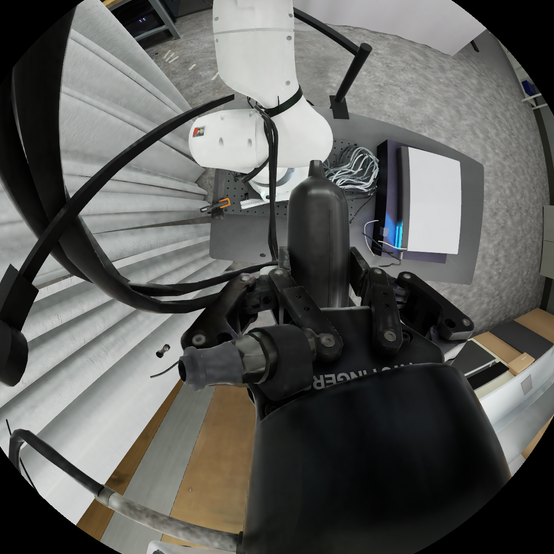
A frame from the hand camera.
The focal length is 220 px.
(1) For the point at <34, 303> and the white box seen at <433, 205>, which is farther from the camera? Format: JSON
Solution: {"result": "white box seen at <433, 205>"}
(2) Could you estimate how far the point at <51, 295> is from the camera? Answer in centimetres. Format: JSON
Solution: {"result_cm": 33.1}
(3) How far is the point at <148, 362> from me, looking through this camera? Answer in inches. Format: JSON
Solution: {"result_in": 21.0}
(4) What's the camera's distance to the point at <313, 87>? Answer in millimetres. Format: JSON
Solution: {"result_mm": 1248}
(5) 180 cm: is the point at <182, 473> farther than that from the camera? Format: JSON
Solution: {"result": false}
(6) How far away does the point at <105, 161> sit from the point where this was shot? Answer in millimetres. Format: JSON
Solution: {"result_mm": 552}
